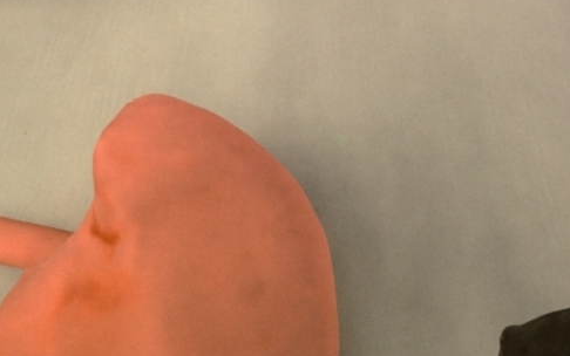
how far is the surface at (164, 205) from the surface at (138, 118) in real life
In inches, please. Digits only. 0.9
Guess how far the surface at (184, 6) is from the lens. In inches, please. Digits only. 9.2
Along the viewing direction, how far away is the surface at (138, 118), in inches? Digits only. 4.2
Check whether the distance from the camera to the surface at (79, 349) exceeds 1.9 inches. Yes
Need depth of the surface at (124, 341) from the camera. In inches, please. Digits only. 4.4
